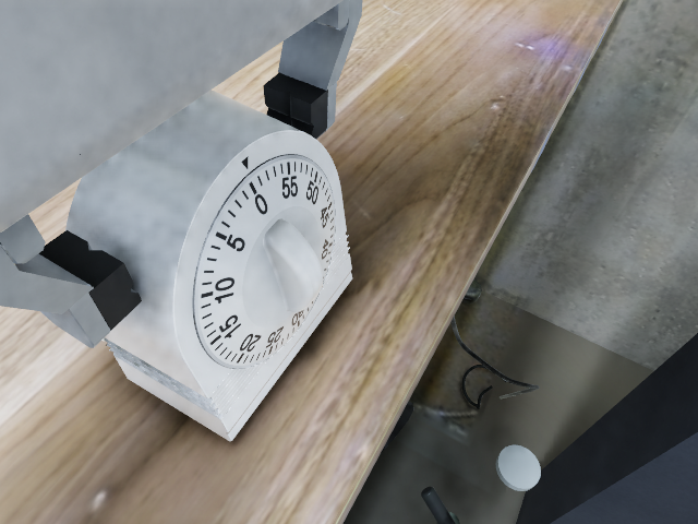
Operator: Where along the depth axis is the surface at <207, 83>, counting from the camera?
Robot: 91mm.
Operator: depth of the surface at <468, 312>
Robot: Roughly 1255mm.
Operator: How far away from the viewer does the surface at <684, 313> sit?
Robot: Roughly 1036mm.
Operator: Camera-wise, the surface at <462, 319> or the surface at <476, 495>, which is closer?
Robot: I'd say the surface at <476, 495>.
